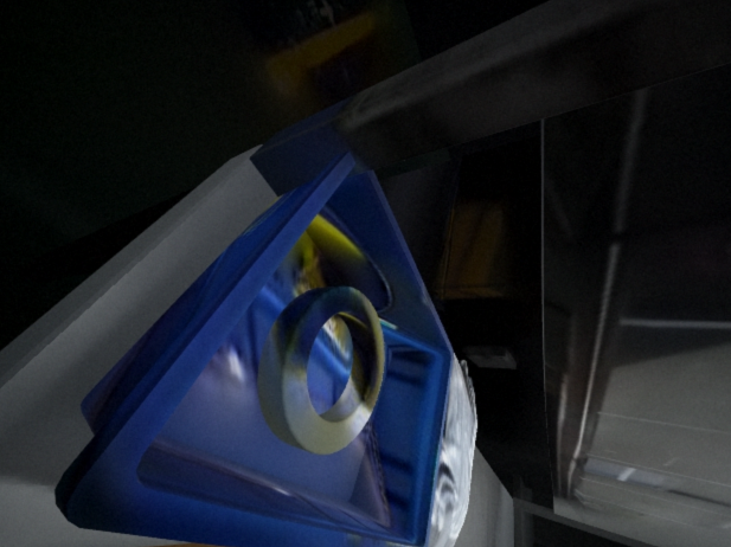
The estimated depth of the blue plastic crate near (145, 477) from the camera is 70 mm.
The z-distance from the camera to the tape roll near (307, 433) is 166 mm.
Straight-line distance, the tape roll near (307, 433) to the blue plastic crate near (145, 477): 108 mm.
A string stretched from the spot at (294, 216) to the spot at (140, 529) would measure 99 mm.
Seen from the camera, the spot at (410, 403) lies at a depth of 275 mm.
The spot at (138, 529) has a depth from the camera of 63 mm.
